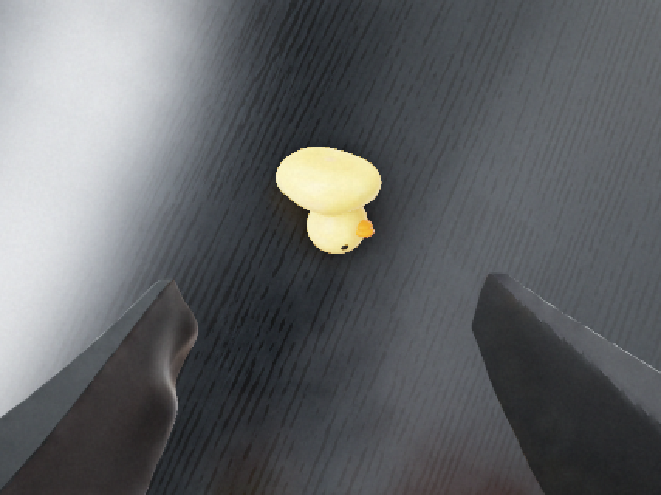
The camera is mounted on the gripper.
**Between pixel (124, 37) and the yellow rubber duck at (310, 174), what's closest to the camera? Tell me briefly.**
The yellow rubber duck at (310, 174), it seems.

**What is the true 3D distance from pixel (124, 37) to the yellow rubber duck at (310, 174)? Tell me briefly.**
Somewhere around 123mm.

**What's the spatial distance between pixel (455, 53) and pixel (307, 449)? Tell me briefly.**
Roughly 223mm.

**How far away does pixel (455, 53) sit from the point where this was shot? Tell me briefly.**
Roughly 181mm.

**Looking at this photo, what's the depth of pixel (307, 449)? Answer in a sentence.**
I'd estimate 164mm.

